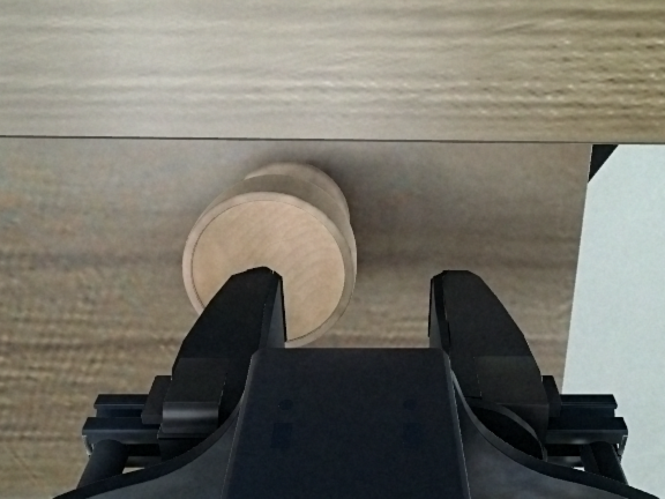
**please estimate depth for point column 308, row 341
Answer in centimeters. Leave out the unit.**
20.2

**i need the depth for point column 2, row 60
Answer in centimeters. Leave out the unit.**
11.0

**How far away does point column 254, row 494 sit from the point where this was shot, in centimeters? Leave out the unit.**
8.0

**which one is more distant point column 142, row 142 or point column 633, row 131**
point column 142, row 142

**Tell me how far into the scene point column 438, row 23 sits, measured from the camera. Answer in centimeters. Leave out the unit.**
10.5

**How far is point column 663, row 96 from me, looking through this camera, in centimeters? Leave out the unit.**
10.7

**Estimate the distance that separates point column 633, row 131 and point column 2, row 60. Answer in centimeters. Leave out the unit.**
9.8

